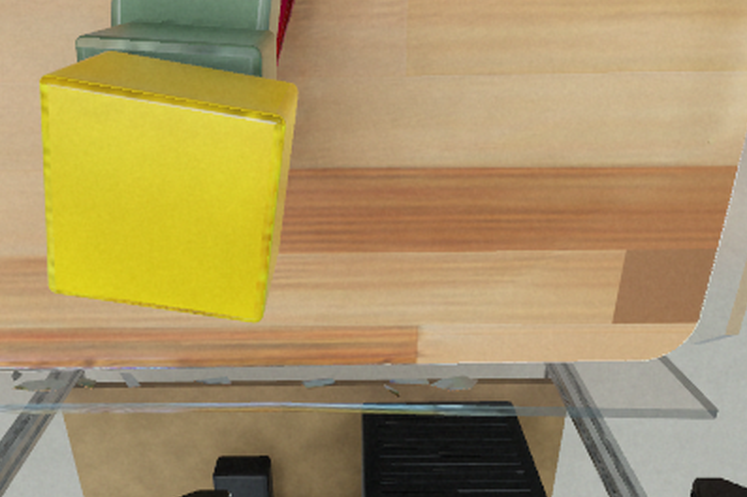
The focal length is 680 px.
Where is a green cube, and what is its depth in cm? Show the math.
Location: (254, 55)
Edge pixels: (77, 38), (276, 55)
Apparent size = sqrt((276 - 77)^2 + (55 - 38)^2) = 200 px
Physical size: about 3.2 cm
Depth = focal length * physical size / apparent size = 680 * 3.2 / 200 = 10.9 cm
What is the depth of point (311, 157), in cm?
22.9
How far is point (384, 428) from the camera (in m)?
0.673
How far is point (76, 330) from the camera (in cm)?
26.0
